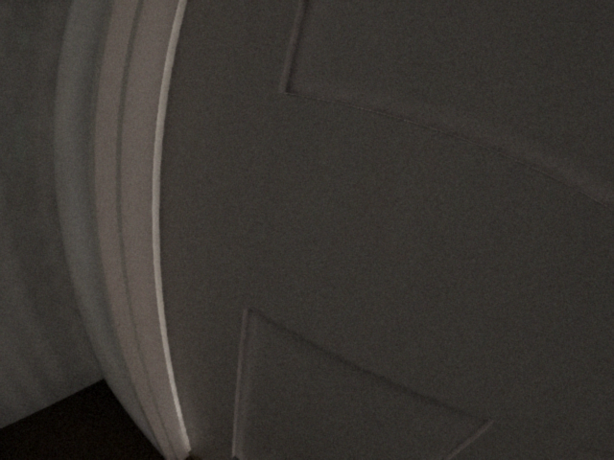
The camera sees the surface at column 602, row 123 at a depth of 83 millimeters.
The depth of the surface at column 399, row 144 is 136 millimeters.
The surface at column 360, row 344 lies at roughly 180 millimeters from the camera.
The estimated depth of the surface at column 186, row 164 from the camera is 213 millimeters.
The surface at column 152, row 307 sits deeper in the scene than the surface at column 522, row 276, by 154 millimeters.
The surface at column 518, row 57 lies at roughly 98 millimeters from the camera.
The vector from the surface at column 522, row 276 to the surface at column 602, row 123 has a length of 95 millimeters.
